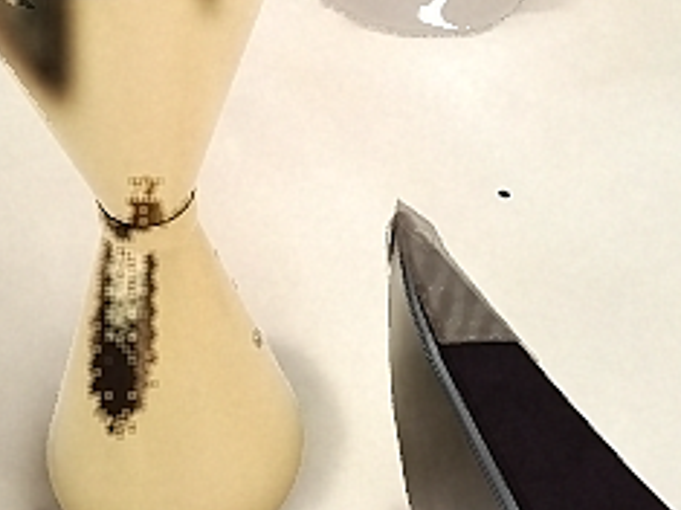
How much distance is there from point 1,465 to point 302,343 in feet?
0.224

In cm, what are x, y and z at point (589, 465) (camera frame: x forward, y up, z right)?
(7.8, -1.7, 2.0)

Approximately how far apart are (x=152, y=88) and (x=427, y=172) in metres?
0.153

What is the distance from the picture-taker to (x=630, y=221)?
0.232 meters

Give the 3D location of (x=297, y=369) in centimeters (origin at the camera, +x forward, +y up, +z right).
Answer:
(19.7, -2.5, -1.0)

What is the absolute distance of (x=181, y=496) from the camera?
158mm

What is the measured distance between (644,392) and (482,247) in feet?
0.158

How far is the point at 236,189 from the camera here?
22.9 cm

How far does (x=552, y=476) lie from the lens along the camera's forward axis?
7.6 centimetres

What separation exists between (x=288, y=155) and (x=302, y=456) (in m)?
0.087

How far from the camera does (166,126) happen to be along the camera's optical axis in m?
0.100

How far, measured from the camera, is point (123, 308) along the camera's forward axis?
134mm

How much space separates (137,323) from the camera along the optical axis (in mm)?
135

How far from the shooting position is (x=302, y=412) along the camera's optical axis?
0.190 metres

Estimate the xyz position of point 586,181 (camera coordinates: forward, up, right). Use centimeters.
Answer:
(24.0, 2.0, 6.5)

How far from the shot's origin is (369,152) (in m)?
0.241
